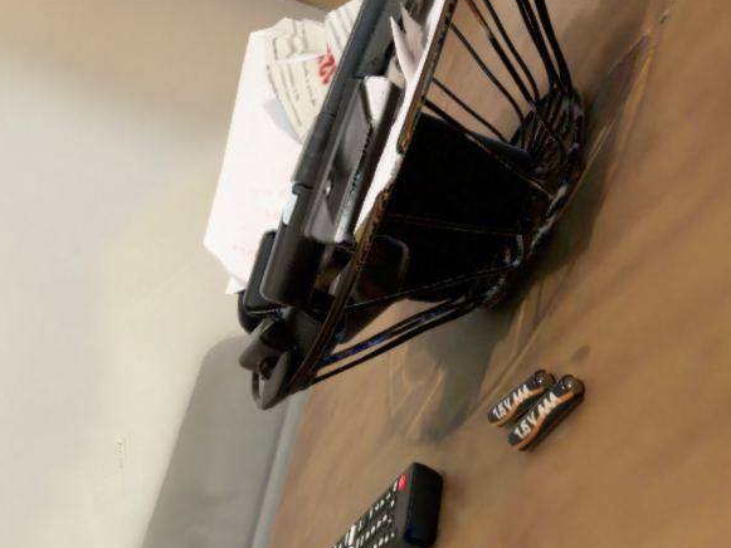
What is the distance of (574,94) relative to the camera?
0.523m

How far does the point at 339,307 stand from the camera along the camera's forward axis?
40.9 centimetres

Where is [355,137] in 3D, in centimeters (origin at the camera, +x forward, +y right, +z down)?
(43.4, -0.6, -5.9)

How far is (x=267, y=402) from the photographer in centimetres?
46.6

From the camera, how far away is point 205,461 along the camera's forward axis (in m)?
1.005

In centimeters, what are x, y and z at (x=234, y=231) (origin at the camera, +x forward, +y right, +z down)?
(56.2, -7.6, -2.5)

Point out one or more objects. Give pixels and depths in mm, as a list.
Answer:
- lettered battery (522, 430): 409 mm
- black remote control (370, 546): 513 mm

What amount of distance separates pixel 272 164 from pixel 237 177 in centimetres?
4.3

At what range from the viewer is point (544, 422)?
40.1 cm

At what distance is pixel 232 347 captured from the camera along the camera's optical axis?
1060 mm

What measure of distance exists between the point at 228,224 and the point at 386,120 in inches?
6.62

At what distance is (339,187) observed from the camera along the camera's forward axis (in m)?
0.433

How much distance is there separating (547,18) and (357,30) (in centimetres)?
10.1

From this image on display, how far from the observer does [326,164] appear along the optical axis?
0.439 meters
